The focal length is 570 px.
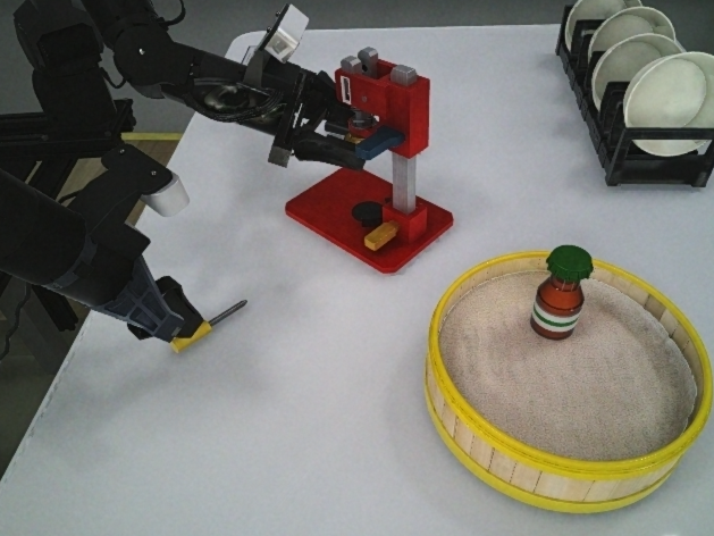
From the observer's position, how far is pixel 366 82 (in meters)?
0.52

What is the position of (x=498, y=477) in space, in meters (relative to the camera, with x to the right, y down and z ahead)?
(0.105, 0.155, 0.421)

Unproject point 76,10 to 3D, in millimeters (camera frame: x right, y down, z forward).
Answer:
(-371, -340, 754)

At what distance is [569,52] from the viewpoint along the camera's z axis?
2.957 feet

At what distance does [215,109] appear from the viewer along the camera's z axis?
553mm

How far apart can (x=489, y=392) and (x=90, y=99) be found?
27.84 inches

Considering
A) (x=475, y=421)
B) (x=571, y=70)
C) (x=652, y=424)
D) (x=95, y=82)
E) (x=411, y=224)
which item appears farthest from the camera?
(x=571, y=70)

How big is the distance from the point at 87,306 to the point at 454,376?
29.3 centimetres

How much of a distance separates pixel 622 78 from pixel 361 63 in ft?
1.41

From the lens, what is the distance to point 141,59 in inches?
20.56

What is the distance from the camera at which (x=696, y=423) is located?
0.39 m

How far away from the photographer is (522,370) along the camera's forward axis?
47.1 centimetres

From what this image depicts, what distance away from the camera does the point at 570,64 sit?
2.910ft

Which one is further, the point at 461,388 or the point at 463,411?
the point at 461,388

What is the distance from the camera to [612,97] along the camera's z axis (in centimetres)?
71.1

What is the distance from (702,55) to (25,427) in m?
1.13
